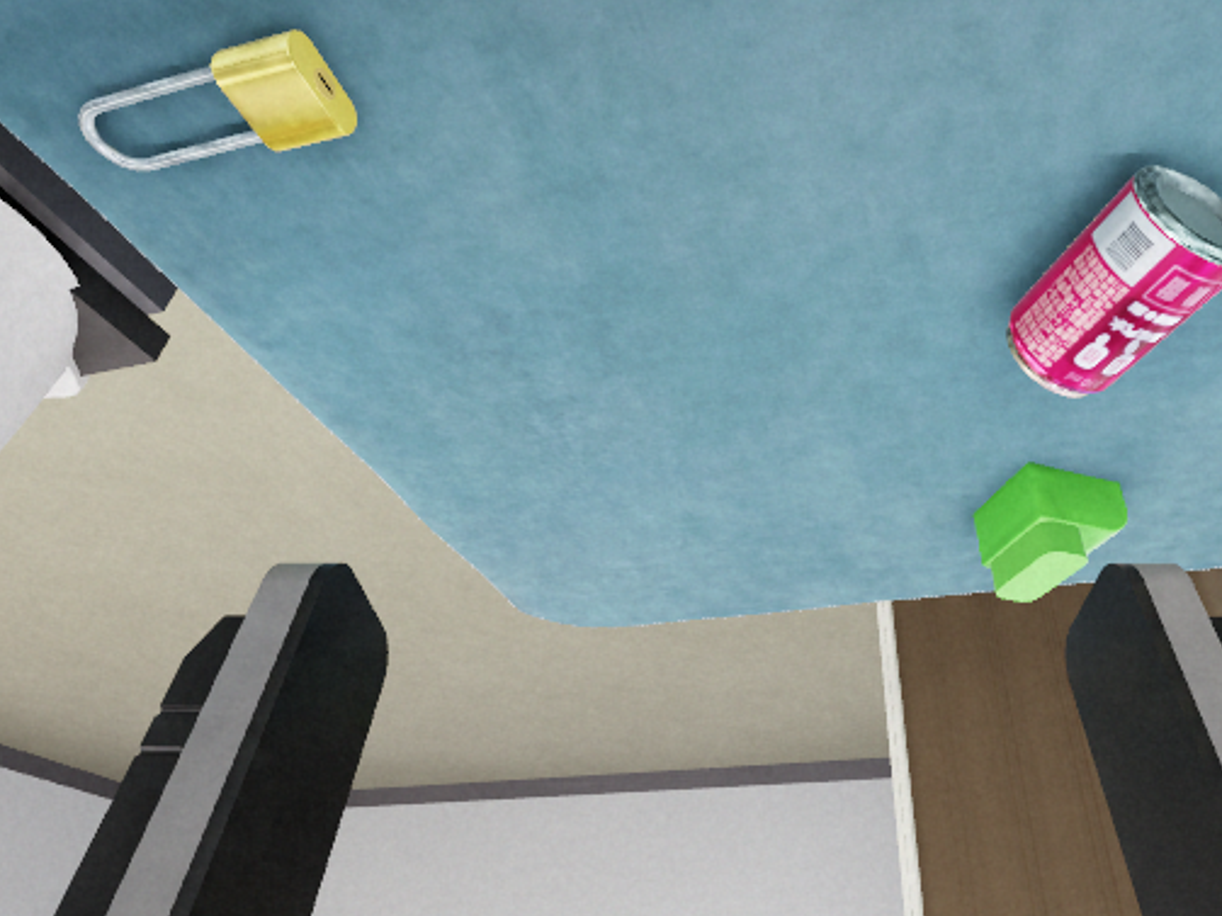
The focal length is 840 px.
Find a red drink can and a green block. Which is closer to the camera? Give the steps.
Red drink can: at (1140, 280), depth ≈ 31.0 cm
Green block: at (1036, 533), depth ≈ 46.7 cm
Comparison: 31.0 < 46.7
Closer to the camera: red drink can
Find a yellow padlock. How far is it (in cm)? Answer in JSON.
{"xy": [273, 100], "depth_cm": 29.5}
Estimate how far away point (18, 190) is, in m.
0.353
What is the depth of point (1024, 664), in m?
1.237
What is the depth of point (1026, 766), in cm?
115.8
